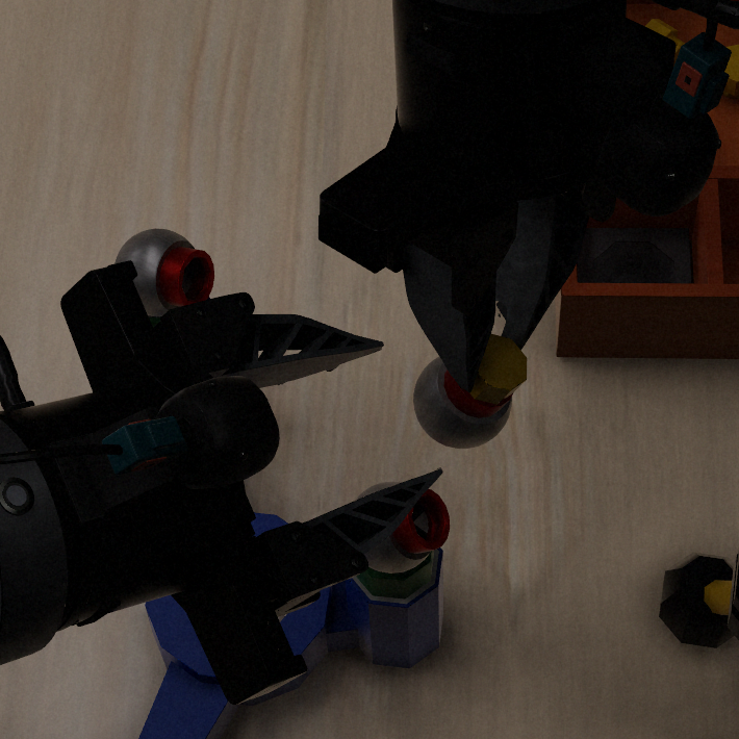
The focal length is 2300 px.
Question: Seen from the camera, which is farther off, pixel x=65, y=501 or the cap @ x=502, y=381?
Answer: The cap @ x=502, y=381

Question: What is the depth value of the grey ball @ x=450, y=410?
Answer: Approx. 777 mm

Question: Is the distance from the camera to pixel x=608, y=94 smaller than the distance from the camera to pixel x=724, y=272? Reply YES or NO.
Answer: YES

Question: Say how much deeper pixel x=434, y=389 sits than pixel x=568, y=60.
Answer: Approx. 124 mm

